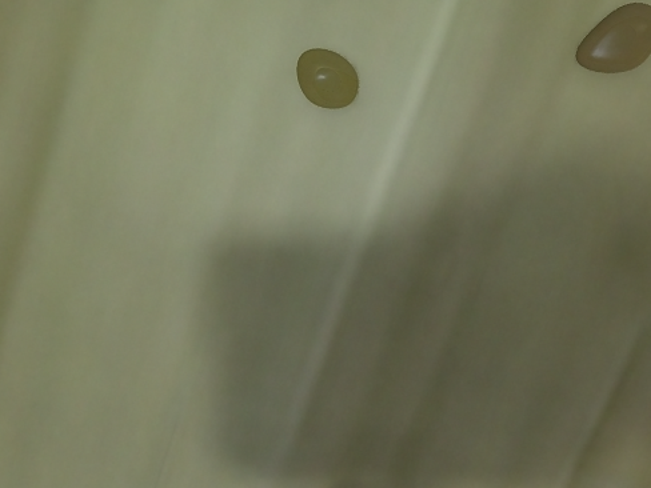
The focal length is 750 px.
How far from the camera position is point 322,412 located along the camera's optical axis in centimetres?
21.2

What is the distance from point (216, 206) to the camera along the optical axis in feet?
0.660

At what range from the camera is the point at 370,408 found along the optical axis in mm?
211

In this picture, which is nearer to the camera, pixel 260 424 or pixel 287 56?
pixel 287 56

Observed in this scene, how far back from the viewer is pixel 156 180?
0.201 metres

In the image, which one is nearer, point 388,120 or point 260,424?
point 388,120

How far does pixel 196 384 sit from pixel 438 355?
6.8 cm

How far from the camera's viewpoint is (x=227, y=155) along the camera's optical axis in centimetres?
19.8

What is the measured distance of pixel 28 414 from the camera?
0.218 m

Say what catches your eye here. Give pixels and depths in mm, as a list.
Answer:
- small polished stone [315, 75]: 186 mm
- brown gemstone [634, 46]: 179 mm

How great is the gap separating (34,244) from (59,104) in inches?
1.51

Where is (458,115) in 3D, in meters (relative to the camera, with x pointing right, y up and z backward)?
(0.034, 0.033, -0.192)

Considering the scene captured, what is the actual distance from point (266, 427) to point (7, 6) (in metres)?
0.129

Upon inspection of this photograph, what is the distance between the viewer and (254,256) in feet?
0.668

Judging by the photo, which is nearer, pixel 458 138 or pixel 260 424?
pixel 458 138

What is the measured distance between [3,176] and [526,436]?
0.523 feet

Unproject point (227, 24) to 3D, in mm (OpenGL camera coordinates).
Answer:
(-24, 54, -191)

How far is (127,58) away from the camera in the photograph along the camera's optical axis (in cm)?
19.4
